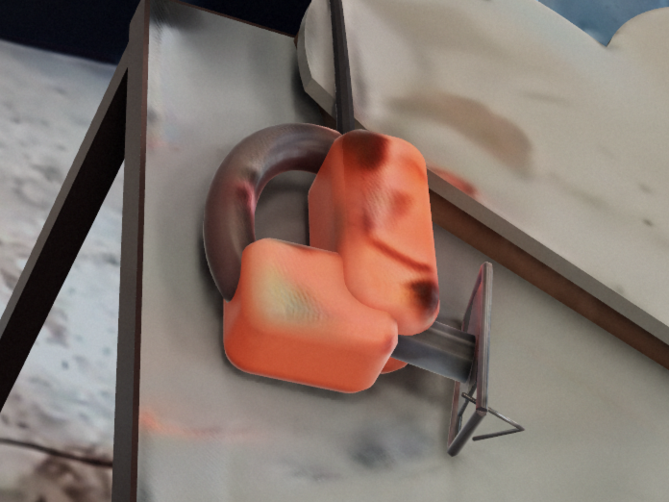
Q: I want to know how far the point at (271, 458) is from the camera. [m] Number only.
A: 1.12
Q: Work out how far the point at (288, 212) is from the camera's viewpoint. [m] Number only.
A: 1.28
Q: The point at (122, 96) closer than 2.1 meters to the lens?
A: yes
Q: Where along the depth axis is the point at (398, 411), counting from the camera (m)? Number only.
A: 1.19
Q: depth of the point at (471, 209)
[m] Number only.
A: 1.30
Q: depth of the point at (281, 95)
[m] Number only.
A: 1.36
